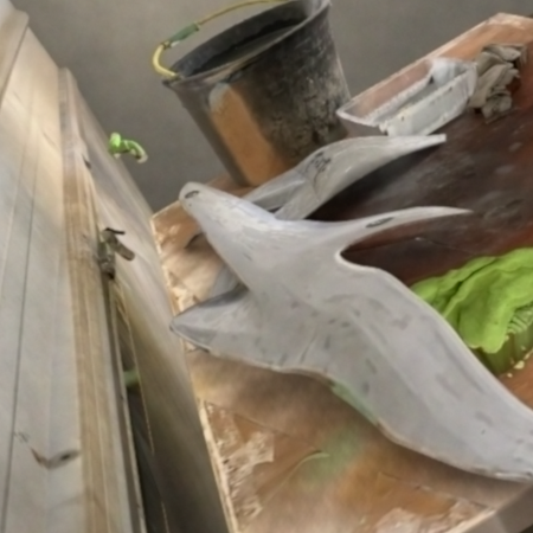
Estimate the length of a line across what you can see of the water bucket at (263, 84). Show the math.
True span ≈ 24.1 cm
Opposite edges: (193, 120), (336, 49)
Apparent span = √((336 - 193)² + (120 - 49)²) = 160 px
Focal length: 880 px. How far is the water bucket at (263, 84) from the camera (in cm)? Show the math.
Distance from the camera = focal length · true span / apparent span = 880 · 24.1 / 160 = 132.6 cm
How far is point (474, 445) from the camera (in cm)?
62.9
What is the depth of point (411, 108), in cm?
117.8
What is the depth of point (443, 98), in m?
1.20
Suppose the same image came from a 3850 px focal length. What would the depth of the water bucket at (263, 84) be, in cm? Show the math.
Distance from the camera = focal length · true span / apparent span = 3850 · 24.1 / 160 = 579.9 cm
